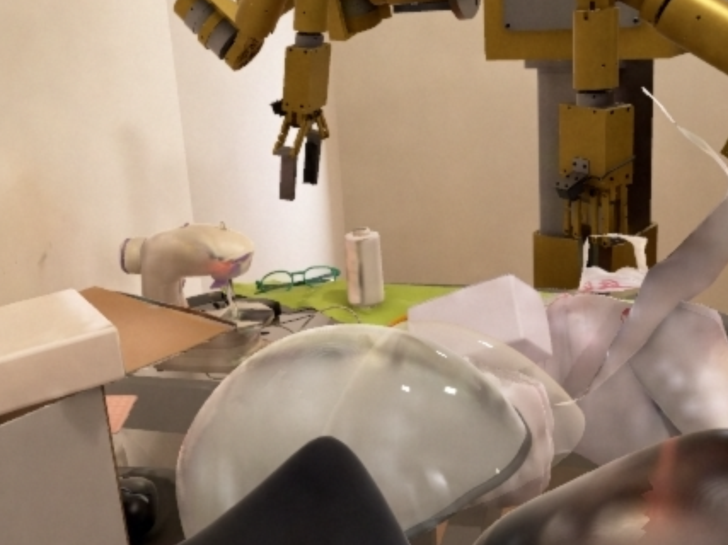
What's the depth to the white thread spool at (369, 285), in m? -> 1.37 m
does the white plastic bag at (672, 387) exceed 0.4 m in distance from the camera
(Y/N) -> Y
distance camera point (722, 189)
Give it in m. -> 2.94 m
